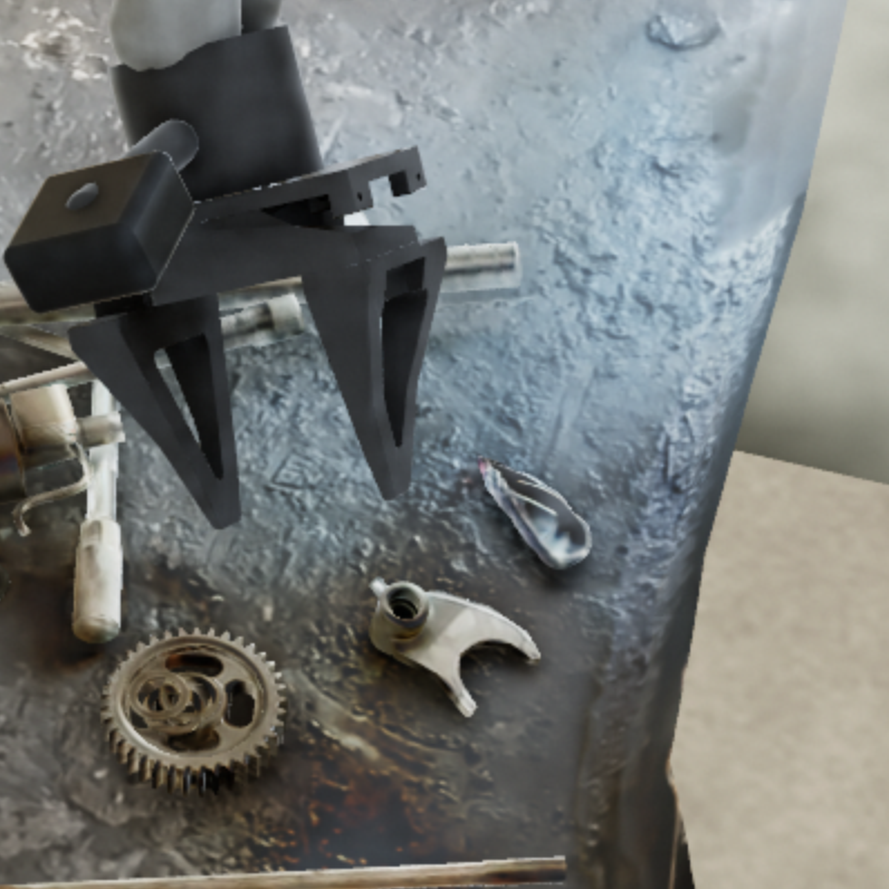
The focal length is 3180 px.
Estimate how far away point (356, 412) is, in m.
0.945
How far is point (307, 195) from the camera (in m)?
0.923
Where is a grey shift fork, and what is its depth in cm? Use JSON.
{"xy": [452, 626], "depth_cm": 117.1}
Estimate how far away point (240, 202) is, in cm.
93.2
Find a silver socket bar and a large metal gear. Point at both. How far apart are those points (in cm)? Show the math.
Silver socket bar: pixel (94, 566), depth ≈ 117.4 cm
Large metal gear: pixel (233, 749), depth ≈ 112.7 cm
Difference in the image plane ≈ 8.1 cm
Depth difference = 117.4 - 112.7 = 4.7 cm
Straight-line distance = sqrt(difference in the image plane^2 + depth difference^2) = sqrt(8.1^2 + 4.7^2) = 9.4 cm
